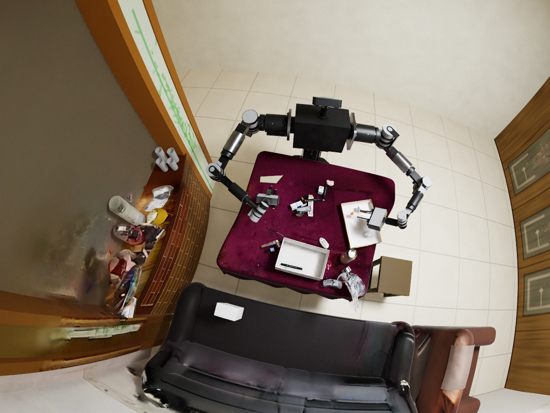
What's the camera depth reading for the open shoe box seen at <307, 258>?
Estimated at 1.5 m.
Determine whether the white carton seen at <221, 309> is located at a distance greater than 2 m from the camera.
No
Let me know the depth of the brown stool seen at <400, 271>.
Its depth is about 1.7 m.
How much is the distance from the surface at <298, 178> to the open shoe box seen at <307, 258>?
Close to 0.6 m.
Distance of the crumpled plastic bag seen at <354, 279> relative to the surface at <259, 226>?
Around 0.7 m.
